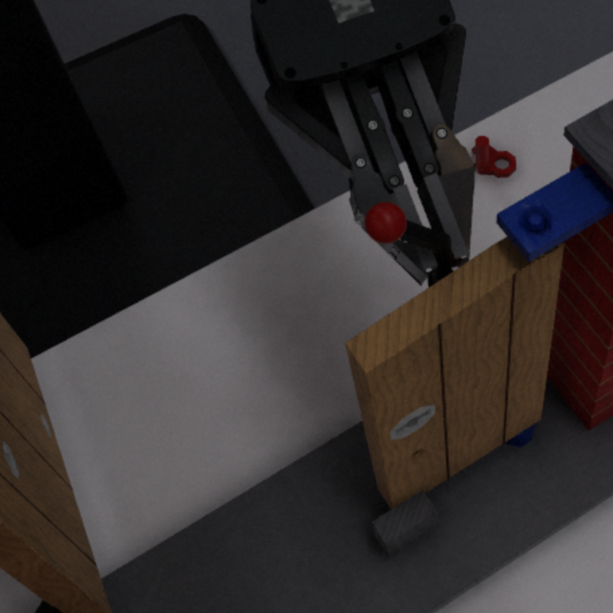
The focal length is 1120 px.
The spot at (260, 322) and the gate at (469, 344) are 24.3 cm apart.
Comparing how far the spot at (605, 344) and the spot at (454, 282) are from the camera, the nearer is the spot at (454, 282).
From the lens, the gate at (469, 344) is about 48.3 cm away.
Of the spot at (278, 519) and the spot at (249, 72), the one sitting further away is the spot at (249, 72).
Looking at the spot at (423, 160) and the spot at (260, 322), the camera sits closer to the spot at (423, 160).
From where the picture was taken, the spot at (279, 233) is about 73.3 cm away.
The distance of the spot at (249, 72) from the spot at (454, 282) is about 143.5 cm.
